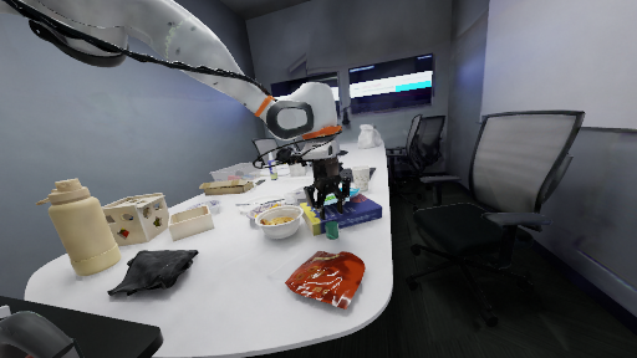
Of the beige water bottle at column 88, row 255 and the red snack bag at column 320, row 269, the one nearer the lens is the red snack bag.
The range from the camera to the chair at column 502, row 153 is 118.0 cm.
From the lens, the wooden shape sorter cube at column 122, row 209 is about 67.8 cm away.
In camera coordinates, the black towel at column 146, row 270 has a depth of 48.8 cm.
